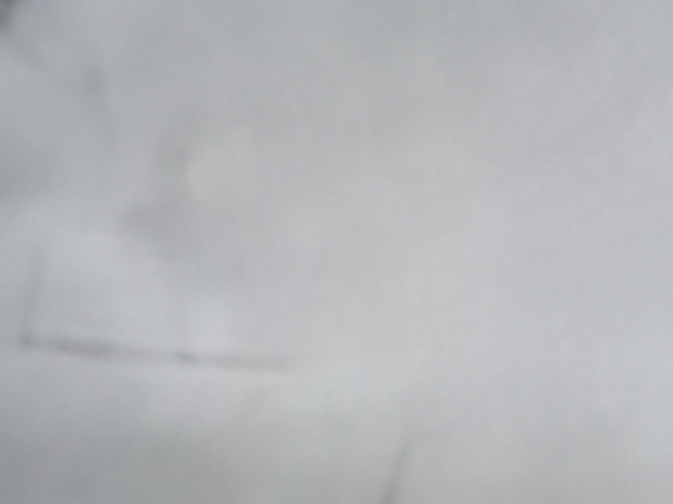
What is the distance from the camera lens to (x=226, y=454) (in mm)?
196

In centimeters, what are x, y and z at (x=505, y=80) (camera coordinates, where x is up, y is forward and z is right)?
(2.3, 20.5, 2.3)

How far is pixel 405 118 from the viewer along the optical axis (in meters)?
0.204

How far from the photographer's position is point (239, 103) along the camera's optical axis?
20.5 cm

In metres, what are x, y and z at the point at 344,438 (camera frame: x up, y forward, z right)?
(-0.025, 0.196, 0.001)

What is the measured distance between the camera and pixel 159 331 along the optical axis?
0.653 feet

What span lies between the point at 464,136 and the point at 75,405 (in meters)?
0.064

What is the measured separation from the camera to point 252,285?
200 millimetres

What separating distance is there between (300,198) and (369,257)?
1.2 centimetres

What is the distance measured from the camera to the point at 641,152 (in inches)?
7.96

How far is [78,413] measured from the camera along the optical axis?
0.197 metres

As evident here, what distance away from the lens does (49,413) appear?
0.647 feet

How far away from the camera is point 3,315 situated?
7.87 inches

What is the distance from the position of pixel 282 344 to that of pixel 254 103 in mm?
34

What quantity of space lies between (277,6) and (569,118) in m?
0.043

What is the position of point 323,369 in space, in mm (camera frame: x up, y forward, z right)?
(-16, 198, -2)
